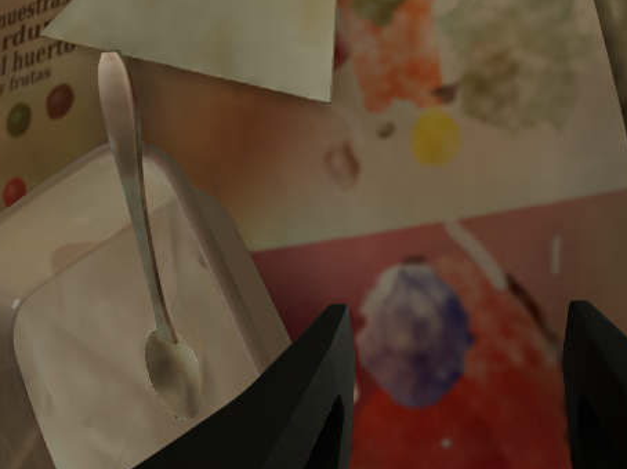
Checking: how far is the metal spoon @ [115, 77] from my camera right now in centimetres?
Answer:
approx. 18.4 centimetres
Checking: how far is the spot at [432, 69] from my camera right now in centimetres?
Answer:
approx. 22.2 centimetres
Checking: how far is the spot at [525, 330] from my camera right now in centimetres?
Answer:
approx. 20.1 centimetres
